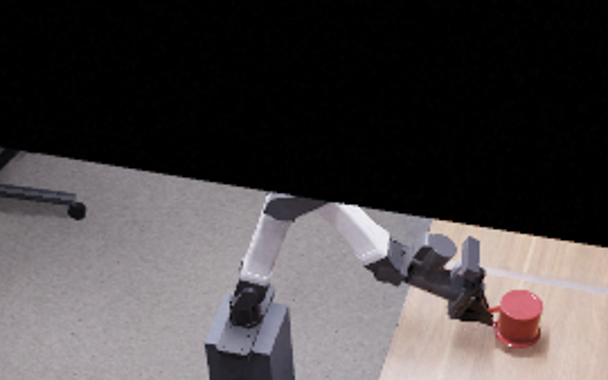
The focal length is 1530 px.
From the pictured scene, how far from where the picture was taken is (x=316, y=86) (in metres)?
1.189

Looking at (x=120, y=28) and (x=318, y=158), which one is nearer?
(x=318, y=158)

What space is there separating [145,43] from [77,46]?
2.19 inches

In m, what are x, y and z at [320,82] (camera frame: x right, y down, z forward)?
(0.013, -0.083, 1.192)

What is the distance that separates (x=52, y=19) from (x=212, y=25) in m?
0.136

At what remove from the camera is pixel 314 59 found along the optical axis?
1.213 m

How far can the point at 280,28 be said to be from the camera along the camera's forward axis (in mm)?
1245

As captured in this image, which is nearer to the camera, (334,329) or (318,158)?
(318,158)

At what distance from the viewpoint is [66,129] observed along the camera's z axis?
1192mm

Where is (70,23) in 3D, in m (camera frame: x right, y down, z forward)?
(-0.193, -0.138, 1.267)

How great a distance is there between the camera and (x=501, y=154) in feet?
3.678

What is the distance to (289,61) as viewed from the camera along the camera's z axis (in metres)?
1.213

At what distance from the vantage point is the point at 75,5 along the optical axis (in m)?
1.284

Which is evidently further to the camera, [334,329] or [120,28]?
[334,329]

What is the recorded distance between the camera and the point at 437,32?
4.030ft

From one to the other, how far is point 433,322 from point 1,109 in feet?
6.628

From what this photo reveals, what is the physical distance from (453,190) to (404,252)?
1.892m
